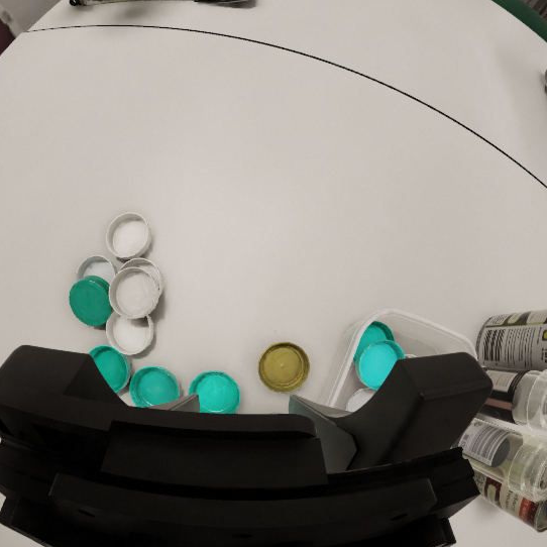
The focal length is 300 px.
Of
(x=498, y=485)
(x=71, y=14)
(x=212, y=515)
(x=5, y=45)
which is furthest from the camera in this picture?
(x=5, y=45)

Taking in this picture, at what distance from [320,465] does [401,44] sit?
0.503m

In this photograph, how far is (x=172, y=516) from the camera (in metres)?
0.024

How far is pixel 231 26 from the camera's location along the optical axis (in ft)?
0.994

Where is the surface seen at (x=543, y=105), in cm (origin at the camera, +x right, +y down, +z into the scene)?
(54.6, -33.1, 36.2)

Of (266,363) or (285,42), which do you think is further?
(285,42)

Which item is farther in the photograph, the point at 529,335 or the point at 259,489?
the point at 529,335

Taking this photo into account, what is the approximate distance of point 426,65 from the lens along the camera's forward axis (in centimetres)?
32.5

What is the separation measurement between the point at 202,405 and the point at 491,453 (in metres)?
0.237

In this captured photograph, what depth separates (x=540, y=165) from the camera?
1.049ft

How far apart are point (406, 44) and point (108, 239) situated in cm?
47.6

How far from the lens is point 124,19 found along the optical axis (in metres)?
0.296

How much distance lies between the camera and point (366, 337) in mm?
242

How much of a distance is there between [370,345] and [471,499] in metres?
0.205

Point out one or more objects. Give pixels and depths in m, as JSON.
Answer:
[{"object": "gold cap", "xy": [280, 360], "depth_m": 0.235}, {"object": "white cap", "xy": [119, 236], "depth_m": 0.240}]

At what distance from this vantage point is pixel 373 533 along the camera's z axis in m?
0.031

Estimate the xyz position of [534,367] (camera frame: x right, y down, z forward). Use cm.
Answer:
(21.6, 7.6, 17.4)

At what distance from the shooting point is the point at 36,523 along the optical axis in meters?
0.023
